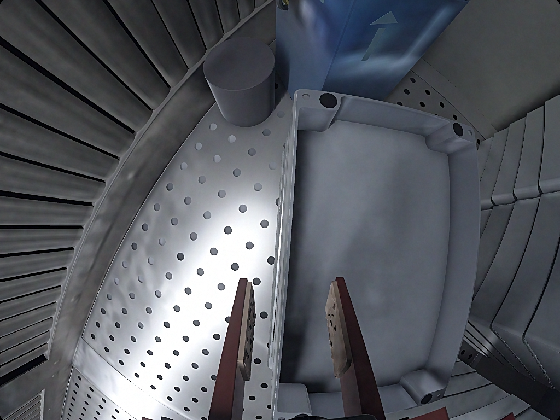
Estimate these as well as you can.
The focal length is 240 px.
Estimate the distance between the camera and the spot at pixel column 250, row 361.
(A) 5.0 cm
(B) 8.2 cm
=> (B) 8.2 cm
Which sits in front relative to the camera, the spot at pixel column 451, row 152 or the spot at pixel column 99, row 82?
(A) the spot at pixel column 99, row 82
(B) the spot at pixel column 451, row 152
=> (A) the spot at pixel column 99, row 82
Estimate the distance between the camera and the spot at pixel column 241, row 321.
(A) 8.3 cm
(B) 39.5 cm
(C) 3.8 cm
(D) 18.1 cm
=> (A) 8.3 cm
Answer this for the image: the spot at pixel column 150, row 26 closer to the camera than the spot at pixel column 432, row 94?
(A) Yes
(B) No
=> (A) Yes
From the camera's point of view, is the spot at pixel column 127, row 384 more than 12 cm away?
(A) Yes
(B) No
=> (A) Yes
